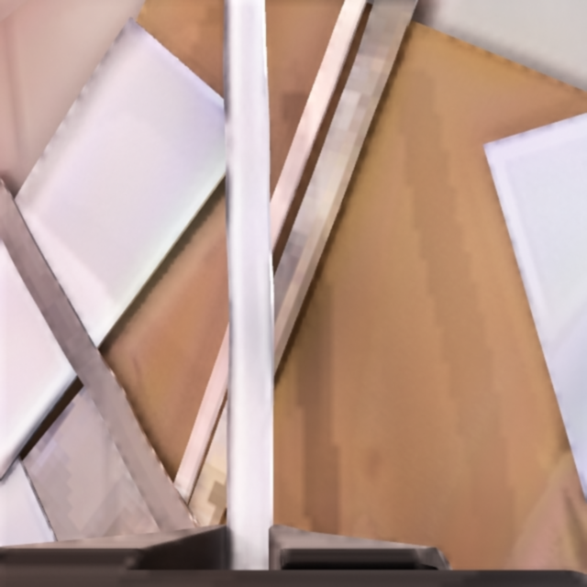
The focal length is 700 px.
Question: Estimate how far from the lens the surface at (261, 556) is. Tell me briefly.
Answer: The surface at (261, 556) sits about 14.0 cm away.

Question: From where this photo was taken, how far away is the long thin strip at (310, 111)? Tell me briefly.
Answer: The long thin strip at (310, 111) sits about 20.7 cm away.

Question: The long narrow strip at (252, 371) or the surface at (296, 24): which one is farther away from the camera? Tell me briefly.
Answer: The surface at (296, 24) is more distant.

Question: Tell me the distance between the camera and the surface at (349, 57). Tell me briefly.
Answer: Approximately 20.8 cm.

Question: Compare the depth of the surface at (105, 357) and the surface at (463, 564); which is closer to the camera? Tell me briefly.
Answer: It's the surface at (463, 564).

Question: What distance separates the surface at (101, 252) from the camera? Tell me briefly.
Answer: The depth is 23.3 cm.

Question: what depth is the surface at (196, 114) at
Tell me briefly.
Answer: Its depth is about 22.3 cm.

